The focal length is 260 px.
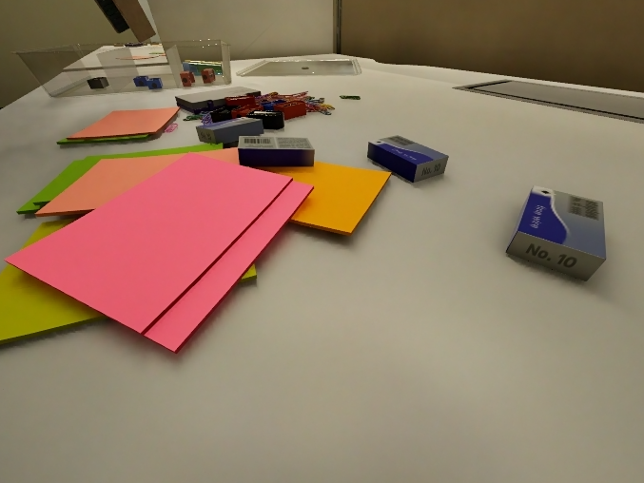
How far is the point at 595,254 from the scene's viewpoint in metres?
0.100

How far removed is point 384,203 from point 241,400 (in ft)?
0.393

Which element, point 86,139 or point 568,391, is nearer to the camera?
point 568,391

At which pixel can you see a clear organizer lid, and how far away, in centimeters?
[340,64], 67.7 centimeters

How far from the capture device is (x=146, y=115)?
11.96 inches

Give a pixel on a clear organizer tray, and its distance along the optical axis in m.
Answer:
(117, 67), 0.402 m

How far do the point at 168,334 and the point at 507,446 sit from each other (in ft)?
0.329

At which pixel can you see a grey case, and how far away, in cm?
[189,105], 31.9 cm

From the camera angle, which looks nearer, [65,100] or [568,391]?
[568,391]

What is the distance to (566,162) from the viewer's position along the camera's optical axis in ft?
0.639

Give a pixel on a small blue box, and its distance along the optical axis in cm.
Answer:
(545, 239), 10.7 cm

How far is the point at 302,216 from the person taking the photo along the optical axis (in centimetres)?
13.6

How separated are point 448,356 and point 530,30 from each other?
2.195 ft

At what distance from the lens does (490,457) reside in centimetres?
6.5

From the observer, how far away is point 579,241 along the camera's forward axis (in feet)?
0.347

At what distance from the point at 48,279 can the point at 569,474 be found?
170 mm

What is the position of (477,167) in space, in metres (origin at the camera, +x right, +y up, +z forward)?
(0.113, 0.054, 0.190)

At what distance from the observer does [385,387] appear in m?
0.078

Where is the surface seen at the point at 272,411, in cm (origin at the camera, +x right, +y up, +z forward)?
(-1.4, -4.7, 7.4)

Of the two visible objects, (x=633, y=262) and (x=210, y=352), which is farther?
(x=633, y=262)

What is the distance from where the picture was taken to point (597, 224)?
0.373 feet
